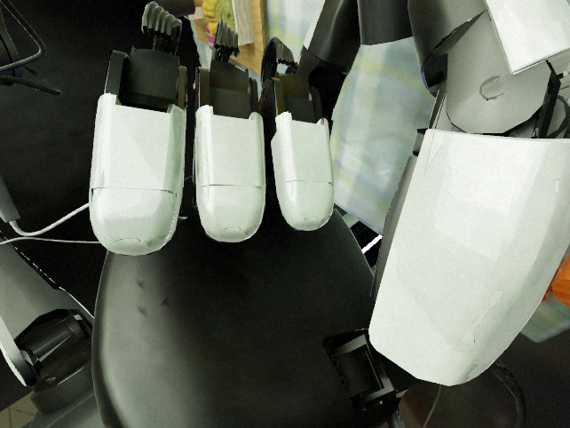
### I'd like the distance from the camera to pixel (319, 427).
Around 2.5 in

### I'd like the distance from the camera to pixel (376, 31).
Around 3.1 in

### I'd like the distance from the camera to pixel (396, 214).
Around 2.1 in

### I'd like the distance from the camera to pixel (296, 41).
Around 9.2 in

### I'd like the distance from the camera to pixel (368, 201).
Around 10.3 in

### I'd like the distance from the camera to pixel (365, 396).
Around 2.9 in

